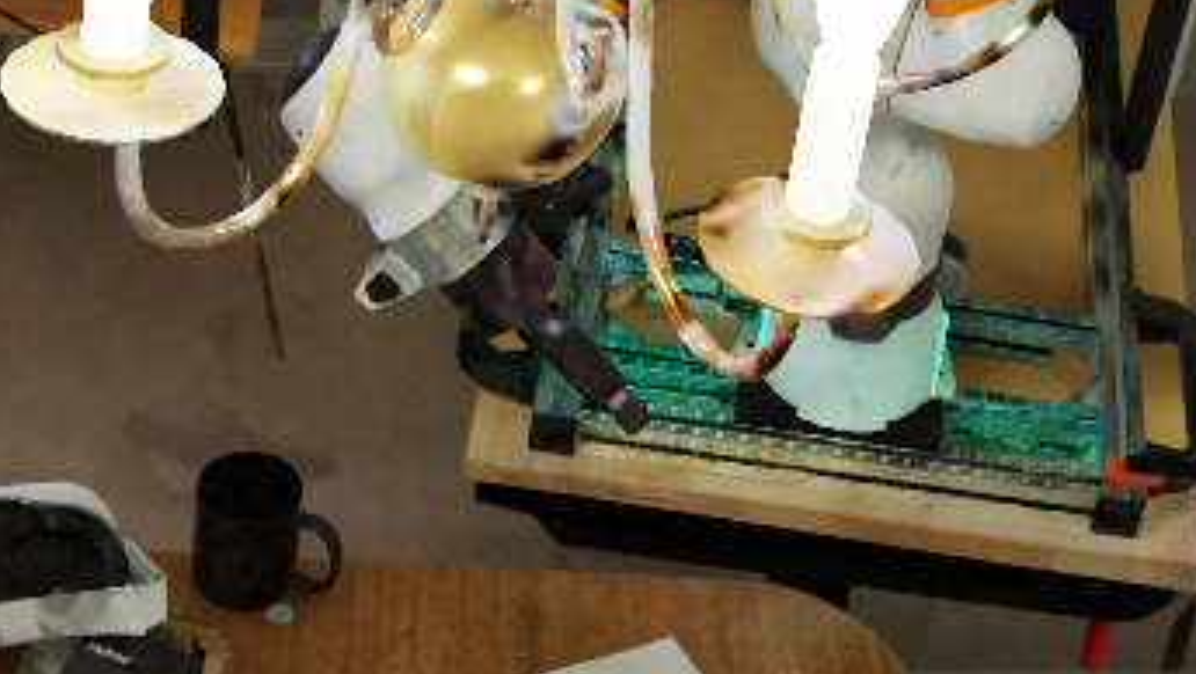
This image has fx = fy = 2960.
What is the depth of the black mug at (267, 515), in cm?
227.8
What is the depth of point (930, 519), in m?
2.42
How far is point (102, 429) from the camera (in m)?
3.60
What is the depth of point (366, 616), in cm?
230.4
